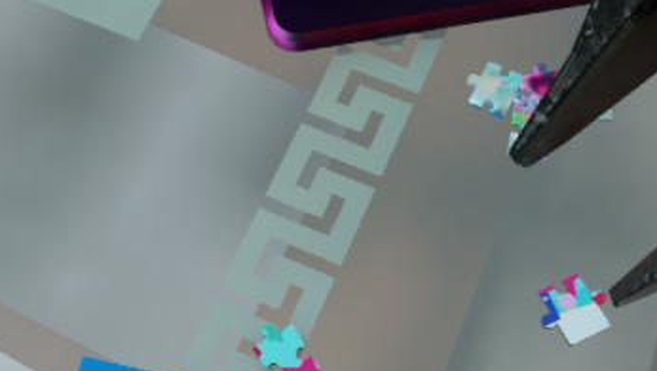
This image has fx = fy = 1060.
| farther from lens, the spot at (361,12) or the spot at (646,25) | the spot at (361,12) |
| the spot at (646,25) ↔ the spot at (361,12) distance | 138 mm |
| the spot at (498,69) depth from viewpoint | 391 mm |
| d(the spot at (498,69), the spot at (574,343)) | 104 mm |
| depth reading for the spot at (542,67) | 392 mm |
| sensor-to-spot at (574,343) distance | 347 mm |
